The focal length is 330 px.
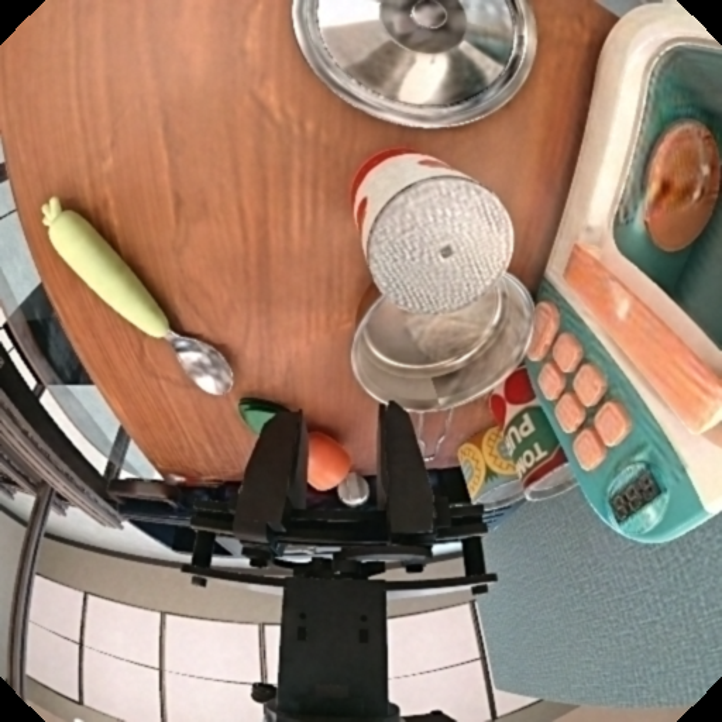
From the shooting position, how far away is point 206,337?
173 millimetres

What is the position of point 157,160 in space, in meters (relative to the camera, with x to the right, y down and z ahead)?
(-0.087, -0.086, 0.103)

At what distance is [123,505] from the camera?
259mm

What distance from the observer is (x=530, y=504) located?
33.2cm

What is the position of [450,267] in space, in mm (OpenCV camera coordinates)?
(26, -27, 92)

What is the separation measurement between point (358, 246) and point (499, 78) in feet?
0.337

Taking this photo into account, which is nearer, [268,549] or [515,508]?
[268,549]

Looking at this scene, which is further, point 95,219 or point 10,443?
point 10,443

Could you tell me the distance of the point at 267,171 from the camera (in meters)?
0.118

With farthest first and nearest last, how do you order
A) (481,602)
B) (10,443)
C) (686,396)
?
(481,602) > (10,443) > (686,396)

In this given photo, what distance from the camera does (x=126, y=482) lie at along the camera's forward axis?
0.248 meters

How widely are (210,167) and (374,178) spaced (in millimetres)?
72

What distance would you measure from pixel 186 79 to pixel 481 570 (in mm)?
205

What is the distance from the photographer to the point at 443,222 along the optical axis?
0.268 feet

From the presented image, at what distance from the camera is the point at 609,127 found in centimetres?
8.9

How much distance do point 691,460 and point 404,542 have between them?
10.8 centimetres

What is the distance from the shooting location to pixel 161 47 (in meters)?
0.069
